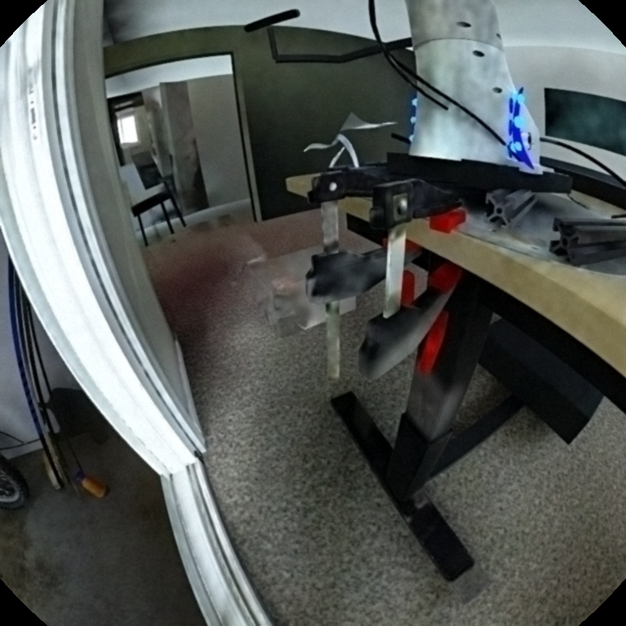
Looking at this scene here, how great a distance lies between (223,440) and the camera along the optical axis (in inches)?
32.33

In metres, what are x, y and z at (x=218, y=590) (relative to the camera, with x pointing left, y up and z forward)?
(0.223, -0.651, 0.406)

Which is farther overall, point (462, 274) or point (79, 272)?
point (79, 272)

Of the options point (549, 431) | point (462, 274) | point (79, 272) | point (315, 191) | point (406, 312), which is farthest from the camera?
point (549, 431)

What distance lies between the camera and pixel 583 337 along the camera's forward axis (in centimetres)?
10.5

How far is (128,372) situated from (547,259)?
27.35 inches

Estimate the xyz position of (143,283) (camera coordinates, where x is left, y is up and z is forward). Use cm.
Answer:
(59.3, 10.4, 86.1)

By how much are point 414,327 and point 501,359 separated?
77.0 centimetres

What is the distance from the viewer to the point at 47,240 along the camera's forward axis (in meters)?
0.33

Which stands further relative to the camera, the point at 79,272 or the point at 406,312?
the point at 79,272

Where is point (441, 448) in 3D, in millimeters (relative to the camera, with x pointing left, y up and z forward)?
(-230, -244, 432)

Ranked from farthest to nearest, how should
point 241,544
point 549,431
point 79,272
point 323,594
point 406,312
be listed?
1. point 549,431
2. point 241,544
3. point 323,594
4. point 79,272
5. point 406,312

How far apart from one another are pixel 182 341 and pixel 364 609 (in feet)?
4.29

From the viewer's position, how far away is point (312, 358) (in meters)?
1.12

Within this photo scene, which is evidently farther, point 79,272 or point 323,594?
point 323,594

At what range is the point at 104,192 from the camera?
55.6 centimetres

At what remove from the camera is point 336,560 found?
1.613ft

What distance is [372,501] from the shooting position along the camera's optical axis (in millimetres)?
618

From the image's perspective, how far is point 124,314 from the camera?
0.50m

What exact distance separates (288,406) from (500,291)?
0.82 m

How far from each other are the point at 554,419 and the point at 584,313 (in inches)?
31.62

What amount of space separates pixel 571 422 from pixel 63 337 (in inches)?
49.34

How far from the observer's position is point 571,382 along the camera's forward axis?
569 mm
